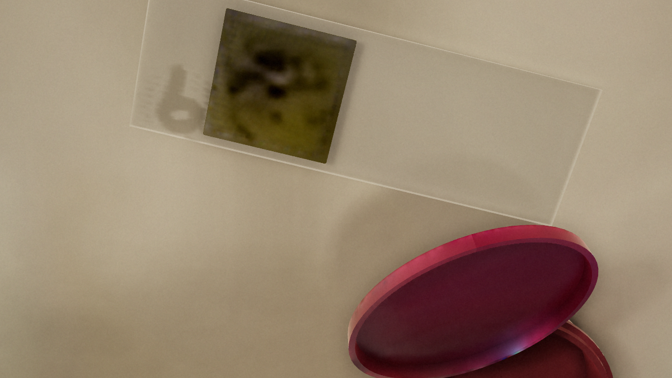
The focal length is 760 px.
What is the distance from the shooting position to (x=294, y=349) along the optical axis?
0.15 meters

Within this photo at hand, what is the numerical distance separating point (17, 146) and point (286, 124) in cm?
4.8

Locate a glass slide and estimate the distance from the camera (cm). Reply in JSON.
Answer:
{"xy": [480, 134], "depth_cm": 13.1}

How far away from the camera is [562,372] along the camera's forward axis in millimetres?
146

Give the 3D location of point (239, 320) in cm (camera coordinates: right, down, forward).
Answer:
(-1.9, 2.5, 14.6)

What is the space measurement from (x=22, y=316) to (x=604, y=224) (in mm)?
111

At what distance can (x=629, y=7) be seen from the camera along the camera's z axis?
12.4 cm

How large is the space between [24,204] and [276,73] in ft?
0.17

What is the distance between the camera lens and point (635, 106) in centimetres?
13.0

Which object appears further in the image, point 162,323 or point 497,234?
point 162,323

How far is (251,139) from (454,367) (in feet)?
0.17

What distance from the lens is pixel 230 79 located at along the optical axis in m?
0.13

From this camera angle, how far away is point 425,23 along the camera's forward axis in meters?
0.13

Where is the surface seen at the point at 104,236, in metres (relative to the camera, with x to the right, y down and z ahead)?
(-0.043, 0.009, 0.141)

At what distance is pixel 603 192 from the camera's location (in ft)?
0.44

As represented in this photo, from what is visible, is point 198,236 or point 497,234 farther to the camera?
point 198,236

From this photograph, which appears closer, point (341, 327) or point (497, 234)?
point (497, 234)

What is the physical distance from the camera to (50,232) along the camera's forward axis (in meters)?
0.14
